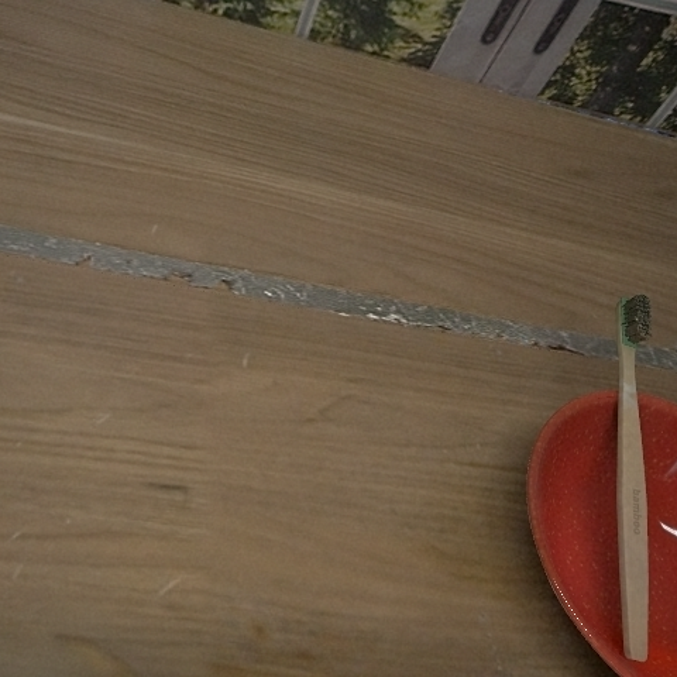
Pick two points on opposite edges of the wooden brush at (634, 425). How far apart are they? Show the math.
Actual size ≈ 18.7 cm
Edges: (633, 296), (636, 661)
Size in the image = sqrt((636 - 633)^2 + (661 - 296)^2) = 365 px
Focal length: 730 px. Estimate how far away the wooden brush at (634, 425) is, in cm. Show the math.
Distance from the camera = focal length * actual size / size in the image = 730 * 18.7 / 365 = 37.4 cm
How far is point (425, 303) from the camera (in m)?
0.472
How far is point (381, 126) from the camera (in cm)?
56.3
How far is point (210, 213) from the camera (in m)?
0.468
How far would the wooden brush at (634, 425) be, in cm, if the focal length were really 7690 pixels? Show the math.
Distance from the camera = focal length * actual size / size in the image = 7690 * 18.7 / 365 = 394.0 cm
